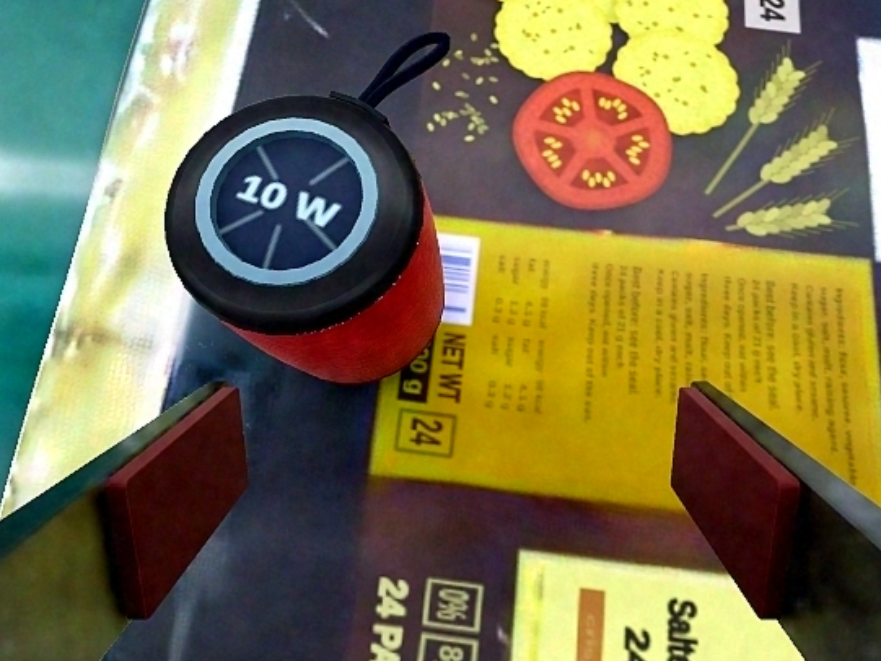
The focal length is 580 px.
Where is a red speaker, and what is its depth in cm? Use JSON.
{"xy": [253, 222], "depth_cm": 15.9}
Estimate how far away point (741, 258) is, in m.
0.245
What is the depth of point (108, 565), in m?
0.083
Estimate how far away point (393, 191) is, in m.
0.160
